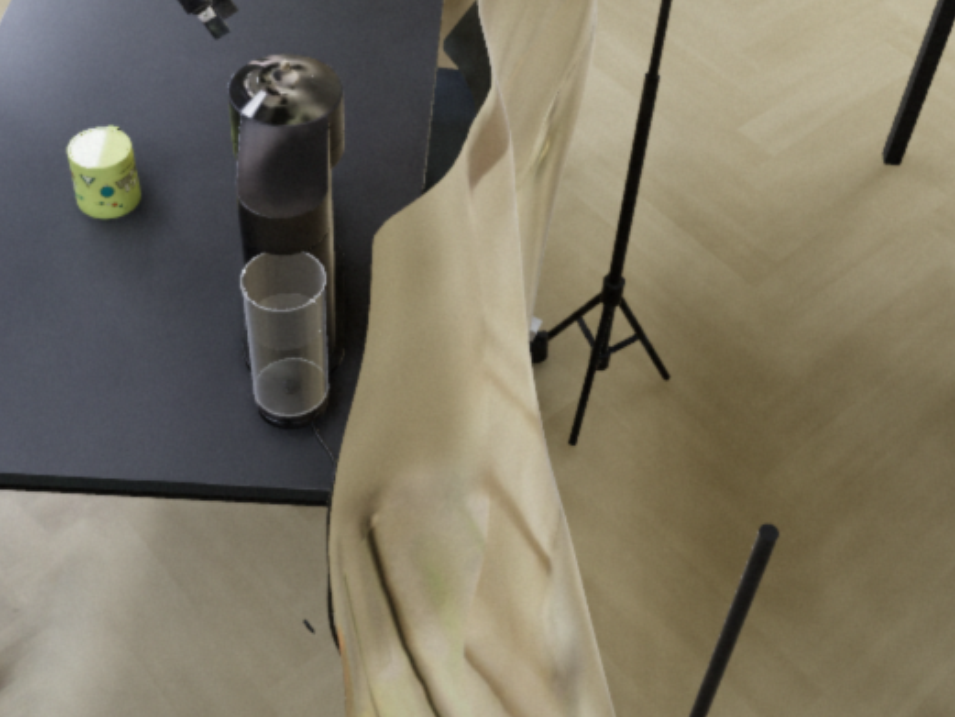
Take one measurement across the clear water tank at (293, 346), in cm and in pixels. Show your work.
Physical span ≈ 8.8 cm
Edge pixels: (249, 351), (326, 343)
Span in pixels = sqrt((326 - 249)^2 + (351 - 343)^2) = 77 px
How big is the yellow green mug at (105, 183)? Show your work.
Physical span ≈ 12.5 cm
Edge pixels: (95, 128), (112, 217)
Span in pixels = sqrt((112 - 95)^2 + (217 - 128)^2) = 91 px
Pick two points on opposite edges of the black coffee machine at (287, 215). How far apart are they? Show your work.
Physical span ≈ 10.4 cm
Edge pixels: (238, 218), (331, 213)
Span in pixels = sqrt((331 - 238)^2 + (218 - 213)^2) = 93 px
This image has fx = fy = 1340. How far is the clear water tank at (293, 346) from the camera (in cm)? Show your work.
Depth = focal length * physical span / span in pixels = 1340 * 8.8 / 77 = 153.1 cm
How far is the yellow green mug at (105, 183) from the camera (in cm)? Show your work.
Depth = focal length * physical span / span in pixels = 1340 * 12.5 / 91 = 184.1 cm
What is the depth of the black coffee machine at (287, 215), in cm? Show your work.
Depth = focal length * physical span / span in pixels = 1340 * 10.4 / 93 = 149.8 cm
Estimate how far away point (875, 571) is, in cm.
245.2
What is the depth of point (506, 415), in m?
1.48
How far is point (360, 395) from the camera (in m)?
1.18
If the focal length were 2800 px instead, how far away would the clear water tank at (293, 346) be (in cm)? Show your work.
Depth = focal length * physical span / span in pixels = 2800 * 8.8 / 77 = 320.0 cm
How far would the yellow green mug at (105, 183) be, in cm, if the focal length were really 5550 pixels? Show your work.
Depth = focal length * physical span / span in pixels = 5550 * 12.5 / 91 = 762.4 cm
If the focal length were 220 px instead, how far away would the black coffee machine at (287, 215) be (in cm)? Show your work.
Depth = focal length * physical span / span in pixels = 220 * 10.4 / 93 = 24.6 cm
